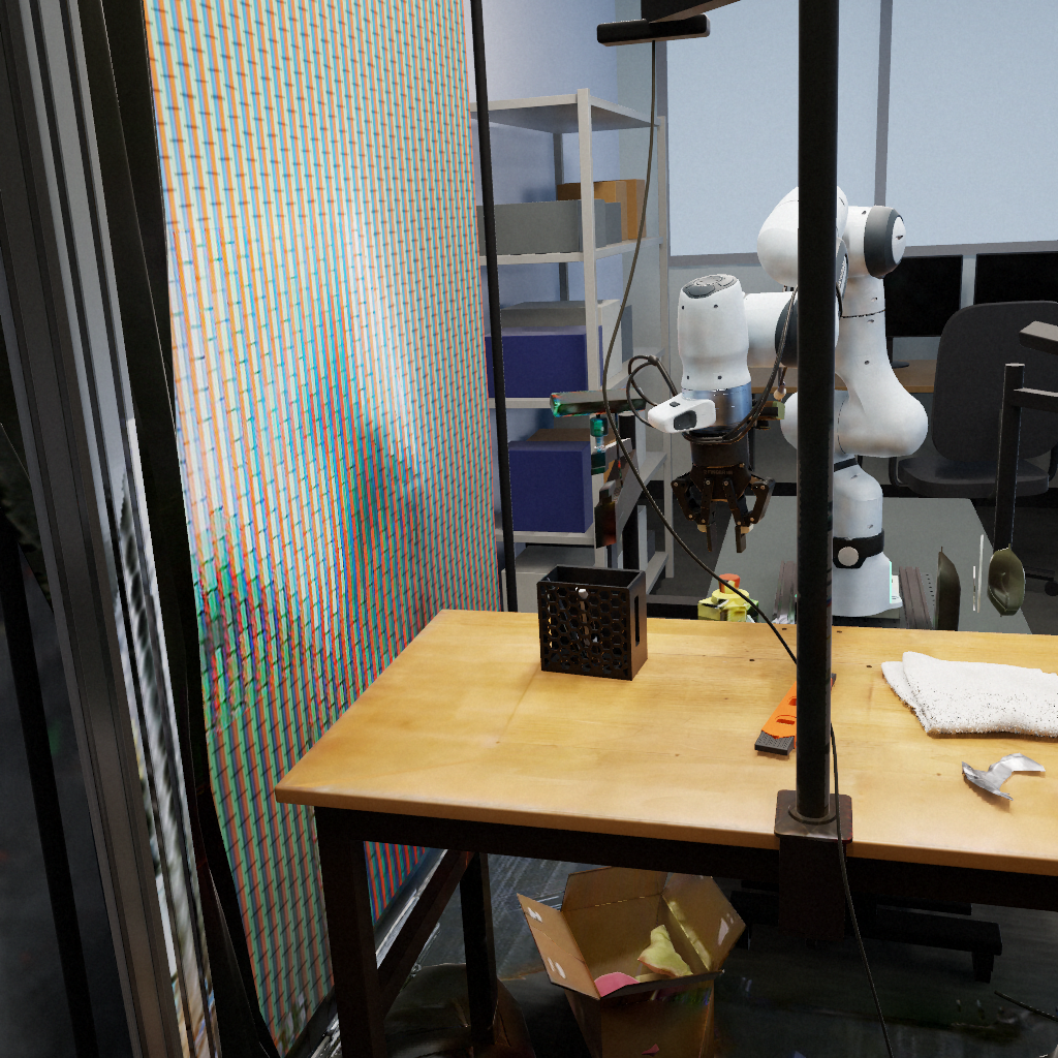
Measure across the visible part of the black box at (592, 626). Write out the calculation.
Physical size ≈ 15.6 cm
Edge pixels: (592, 566), (592, 676)
Apparent size = 676 − 566 = 110 px
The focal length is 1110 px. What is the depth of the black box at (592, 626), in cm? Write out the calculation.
Depth = focal length × physical size ÷ apparent size = 1110 × 15.6 ÷ 110 = 157.4 cm
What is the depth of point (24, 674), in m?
1.289
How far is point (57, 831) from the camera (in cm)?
135.4
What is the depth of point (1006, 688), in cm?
140.8
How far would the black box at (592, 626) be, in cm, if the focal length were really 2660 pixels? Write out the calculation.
Depth = focal length × physical size ÷ apparent size = 2660 × 15.6 ÷ 110 = 377.2 cm
